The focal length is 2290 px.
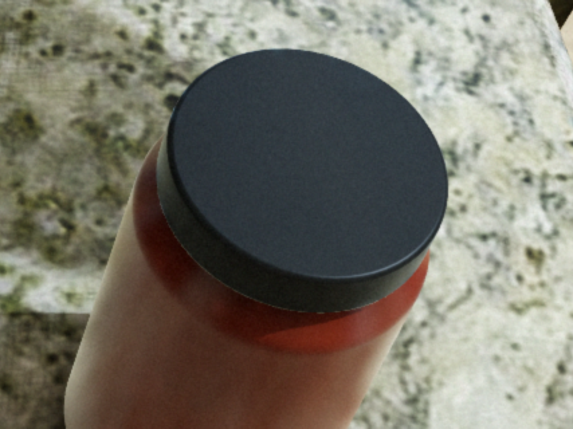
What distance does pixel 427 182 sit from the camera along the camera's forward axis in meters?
0.52

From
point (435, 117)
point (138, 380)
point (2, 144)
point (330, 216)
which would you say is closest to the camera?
point (330, 216)

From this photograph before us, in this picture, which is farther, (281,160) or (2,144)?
(2,144)

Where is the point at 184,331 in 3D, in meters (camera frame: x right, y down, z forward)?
(-0.023, 0.027, 0.522)

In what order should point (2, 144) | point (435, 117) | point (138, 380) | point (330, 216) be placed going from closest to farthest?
point (330, 216)
point (138, 380)
point (2, 144)
point (435, 117)

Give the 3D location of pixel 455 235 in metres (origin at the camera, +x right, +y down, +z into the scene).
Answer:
(0.050, 0.006, 0.675)

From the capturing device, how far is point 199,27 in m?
0.70

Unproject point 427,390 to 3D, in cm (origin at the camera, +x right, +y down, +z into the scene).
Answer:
(3.9, 4.9, 64.0)

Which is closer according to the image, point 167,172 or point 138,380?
point 167,172

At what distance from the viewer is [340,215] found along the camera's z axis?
20.10 inches

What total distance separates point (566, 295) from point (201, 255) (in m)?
0.19

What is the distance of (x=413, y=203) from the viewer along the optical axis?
51.8cm

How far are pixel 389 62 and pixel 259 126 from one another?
0.19 metres

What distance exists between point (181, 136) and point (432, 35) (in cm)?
22.2

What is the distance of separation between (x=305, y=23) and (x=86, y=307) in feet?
0.43

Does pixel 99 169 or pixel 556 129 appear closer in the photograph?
pixel 99 169

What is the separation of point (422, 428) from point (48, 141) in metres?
0.14

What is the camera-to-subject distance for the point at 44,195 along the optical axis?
0.65 meters

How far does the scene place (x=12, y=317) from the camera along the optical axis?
0.62 metres

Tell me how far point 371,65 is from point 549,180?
6.5 centimetres

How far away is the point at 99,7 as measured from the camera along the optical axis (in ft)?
2.27

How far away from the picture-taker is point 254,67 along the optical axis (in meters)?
0.53

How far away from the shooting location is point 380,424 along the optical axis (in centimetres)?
62.9
